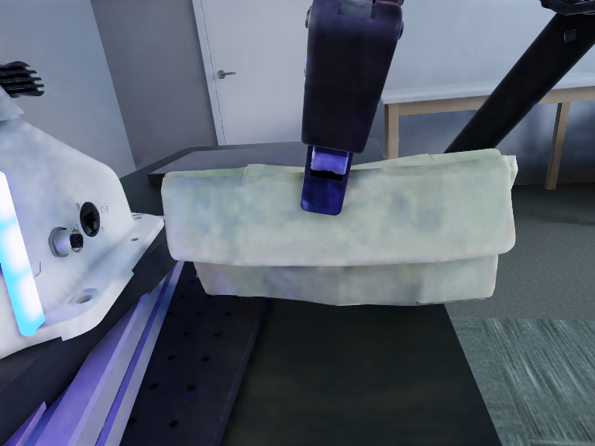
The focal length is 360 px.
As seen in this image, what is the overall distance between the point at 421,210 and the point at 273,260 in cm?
8.5

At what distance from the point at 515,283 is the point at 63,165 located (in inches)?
68.17

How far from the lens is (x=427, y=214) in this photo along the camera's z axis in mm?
196

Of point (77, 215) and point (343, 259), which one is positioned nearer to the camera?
point (343, 259)

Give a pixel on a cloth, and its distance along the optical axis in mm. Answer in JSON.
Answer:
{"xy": [243, 223], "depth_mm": 202}

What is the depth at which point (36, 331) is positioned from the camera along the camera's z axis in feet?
0.580

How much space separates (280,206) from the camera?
0.651ft

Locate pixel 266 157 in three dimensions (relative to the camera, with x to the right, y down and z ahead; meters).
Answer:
(-0.070, -0.150, 0.831)

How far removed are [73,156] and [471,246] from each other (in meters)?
0.250

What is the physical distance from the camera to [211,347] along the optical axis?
25.7cm

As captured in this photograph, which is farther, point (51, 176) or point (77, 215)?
point (77, 215)

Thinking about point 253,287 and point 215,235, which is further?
point 253,287

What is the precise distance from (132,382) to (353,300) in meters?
0.149

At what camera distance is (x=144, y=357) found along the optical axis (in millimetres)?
238

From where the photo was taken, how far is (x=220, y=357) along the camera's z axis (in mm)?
247

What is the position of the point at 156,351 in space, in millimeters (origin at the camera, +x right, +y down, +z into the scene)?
(-100, 91, 258)

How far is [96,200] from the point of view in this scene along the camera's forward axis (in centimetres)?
25.1

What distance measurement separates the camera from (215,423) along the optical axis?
0.654 feet
